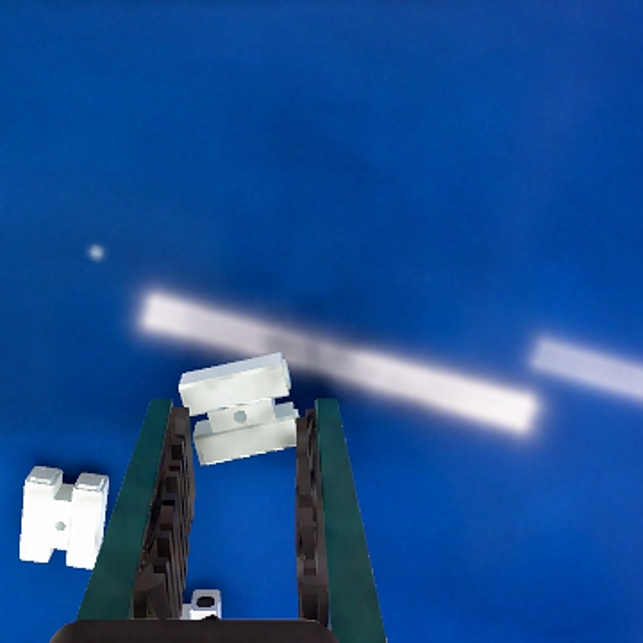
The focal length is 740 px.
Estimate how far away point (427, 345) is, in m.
0.165
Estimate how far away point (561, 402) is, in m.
0.169
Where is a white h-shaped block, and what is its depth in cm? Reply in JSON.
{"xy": [245, 433], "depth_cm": 14.3}
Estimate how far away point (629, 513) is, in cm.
17.7
